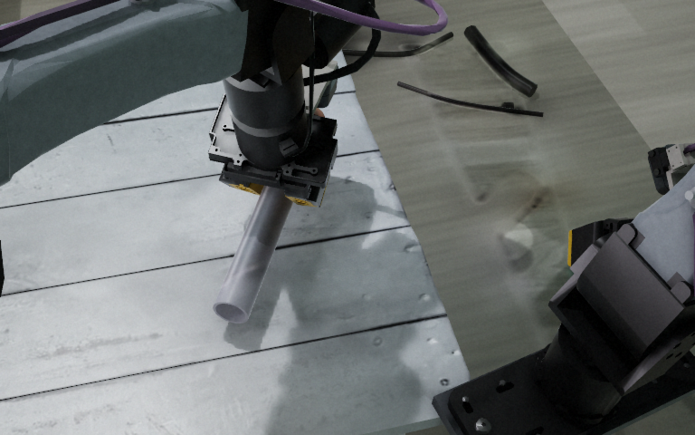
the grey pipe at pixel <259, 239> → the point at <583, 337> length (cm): 26.7
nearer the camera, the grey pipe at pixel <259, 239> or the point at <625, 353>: point at <625, 353>
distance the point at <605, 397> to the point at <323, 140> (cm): 28.7
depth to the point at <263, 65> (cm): 50.4
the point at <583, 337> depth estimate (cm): 56.3
